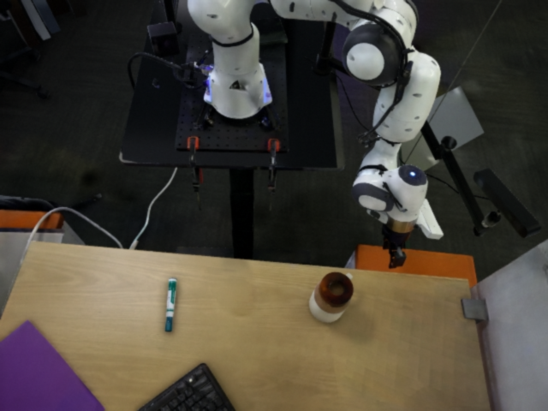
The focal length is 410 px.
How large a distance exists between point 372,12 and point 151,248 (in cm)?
149.5

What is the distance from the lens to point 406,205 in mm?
994

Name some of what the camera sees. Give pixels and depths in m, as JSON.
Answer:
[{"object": "white cup", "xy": [324, 310], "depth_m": 0.937}, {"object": "green marker", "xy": [171, 281], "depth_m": 1.020}]

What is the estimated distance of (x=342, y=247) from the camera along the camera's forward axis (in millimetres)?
1964

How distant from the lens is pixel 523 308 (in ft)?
2.970

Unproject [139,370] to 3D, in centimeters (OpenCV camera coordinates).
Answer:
(-30.9, 38.0, 93.4)

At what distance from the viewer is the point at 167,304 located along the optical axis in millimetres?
996

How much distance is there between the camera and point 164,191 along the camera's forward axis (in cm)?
205.8

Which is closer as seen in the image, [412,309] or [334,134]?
[412,309]

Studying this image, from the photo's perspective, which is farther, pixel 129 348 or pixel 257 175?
pixel 257 175

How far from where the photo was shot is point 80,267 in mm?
1044

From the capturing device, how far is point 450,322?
102.9cm

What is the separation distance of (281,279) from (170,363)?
333 millimetres

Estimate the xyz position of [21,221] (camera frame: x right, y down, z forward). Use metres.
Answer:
(-0.831, 0.052, 1.336)

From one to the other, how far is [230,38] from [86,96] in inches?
70.32

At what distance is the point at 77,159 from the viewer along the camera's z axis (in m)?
2.121

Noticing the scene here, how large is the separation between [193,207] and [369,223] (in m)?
0.882

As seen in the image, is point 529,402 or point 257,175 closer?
point 529,402
